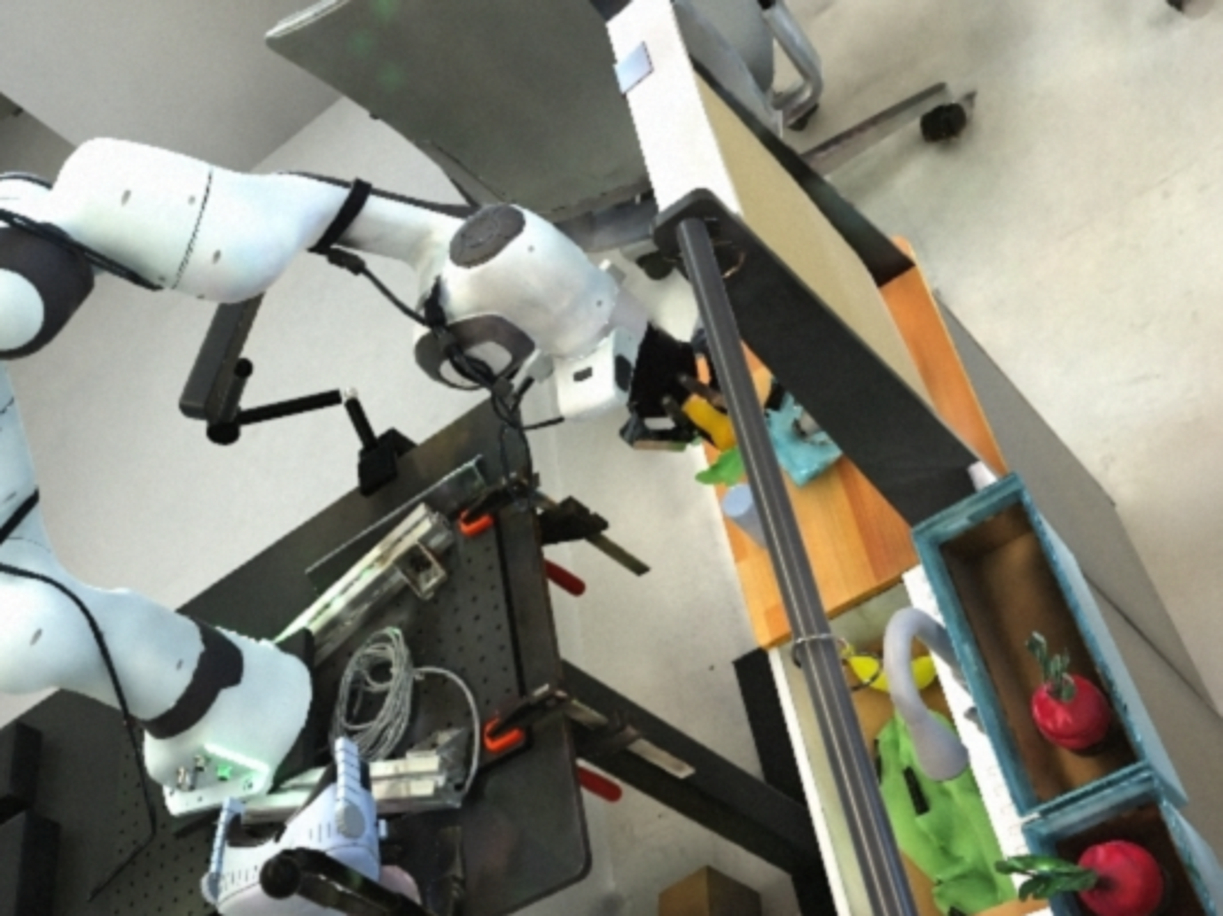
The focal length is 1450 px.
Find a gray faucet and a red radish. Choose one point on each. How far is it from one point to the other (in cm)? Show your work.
Gray faucet: pixel (939, 758), depth ≈ 108.9 cm
Red radish: pixel (1081, 705), depth ≈ 102.4 cm
Difference in the image plane ≈ 9.5 cm
Depth difference = 108.9 - 102.4 = 6.5 cm
Distance = sqrt(difference in the image plane^2 + depth difference^2) = sqrt(9.5^2 + 6.5^2) = 11.5 cm
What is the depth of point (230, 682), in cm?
145.7
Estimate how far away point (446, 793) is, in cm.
137.4
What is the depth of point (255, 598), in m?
1.79
